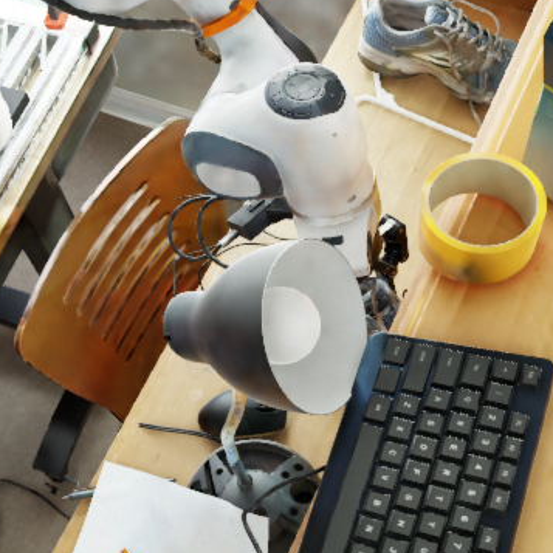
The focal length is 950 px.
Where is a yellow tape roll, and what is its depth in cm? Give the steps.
Position in the image: (445, 177)
Edges: (457, 280), (499, 155)
Size in the image = sqrt((499 - 457)^2 + (280 - 155)^2) = 132 px
True size ≈ 10.1 cm
Distance = focal length * true size / size in the image = 950 * 10.1 / 132 = 72.7 cm
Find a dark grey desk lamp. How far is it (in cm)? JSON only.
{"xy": [285, 326], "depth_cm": 67.3}
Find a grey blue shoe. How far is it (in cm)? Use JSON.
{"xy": [477, 76], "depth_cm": 127.1}
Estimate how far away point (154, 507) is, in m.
1.112
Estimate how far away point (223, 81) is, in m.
0.925
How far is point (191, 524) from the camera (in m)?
1.046
